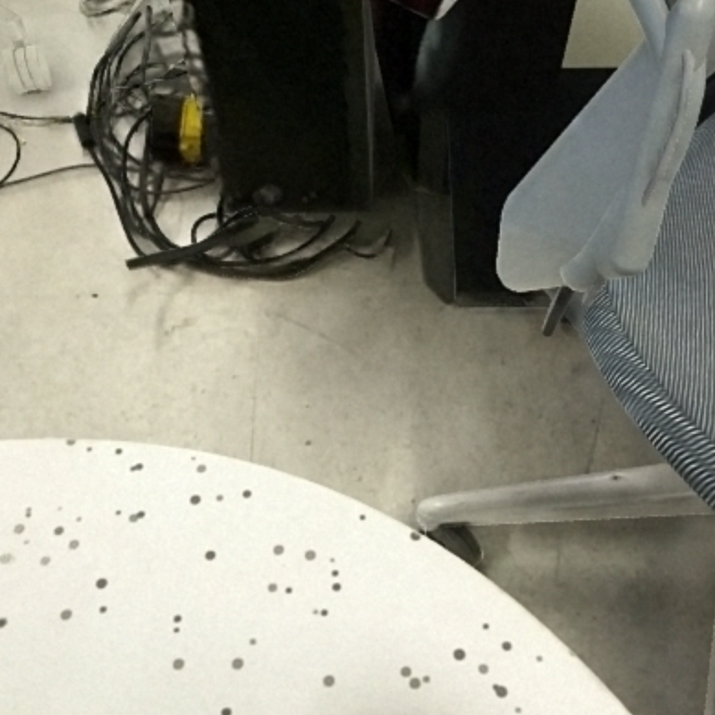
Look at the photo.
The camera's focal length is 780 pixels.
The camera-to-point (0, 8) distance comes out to 1.264 m.
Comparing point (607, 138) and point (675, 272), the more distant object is point (675, 272).
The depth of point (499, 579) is 0.794 m.
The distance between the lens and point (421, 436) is 0.902 m.
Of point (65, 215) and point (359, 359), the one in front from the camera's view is point (359, 359).
